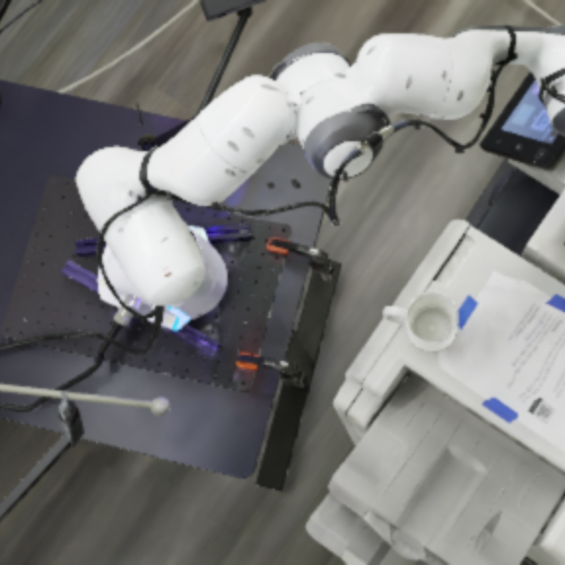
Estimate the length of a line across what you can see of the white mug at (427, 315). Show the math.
Real span ~ 9.4 cm
Edge pixels: (408, 337), (445, 295)
Span in the image = sqrt((445 - 408)**2 + (337 - 295)**2) = 56 px
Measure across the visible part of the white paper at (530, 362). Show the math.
Real span ~ 24.0 cm
Edge pixels: (502, 418), (564, 298)
Span in the image = sqrt((564 - 502)**2 + (418 - 298)**2) = 135 px
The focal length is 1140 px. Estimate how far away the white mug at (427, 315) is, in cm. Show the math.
Distance from the camera = focal length * real span / span in the image = 1140 * 9.4 / 56 = 191.4 cm
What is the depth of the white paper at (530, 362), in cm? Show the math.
Distance from the camera = focal length * real span / span in the image = 1140 * 24.0 / 135 = 202.7 cm
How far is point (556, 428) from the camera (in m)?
1.958
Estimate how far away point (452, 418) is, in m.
2.059
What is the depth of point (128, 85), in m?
3.219
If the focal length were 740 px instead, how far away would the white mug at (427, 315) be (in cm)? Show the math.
Distance from the camera = focal length * real span / span in the image = 740 * 9.4 / 56 = 124.2 cm
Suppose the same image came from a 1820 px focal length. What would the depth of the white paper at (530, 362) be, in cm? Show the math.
Distance from the camera = focal length * real span / span in the image = 1820 * 24.0 / 135 = 323.6 cm
